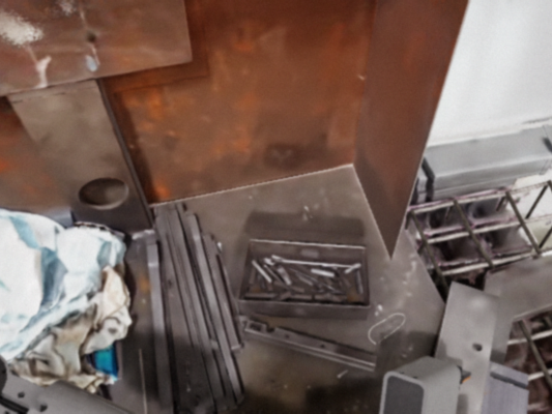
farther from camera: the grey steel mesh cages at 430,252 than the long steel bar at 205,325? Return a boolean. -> True
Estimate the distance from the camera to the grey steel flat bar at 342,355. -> 71.8 centimetres
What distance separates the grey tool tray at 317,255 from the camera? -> 80.2 centimetres
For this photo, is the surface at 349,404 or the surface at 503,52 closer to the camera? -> The surface at 349,404
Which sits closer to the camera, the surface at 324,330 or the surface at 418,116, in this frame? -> The surface at 418,116
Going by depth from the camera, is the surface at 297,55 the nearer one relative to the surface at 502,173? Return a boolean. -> True
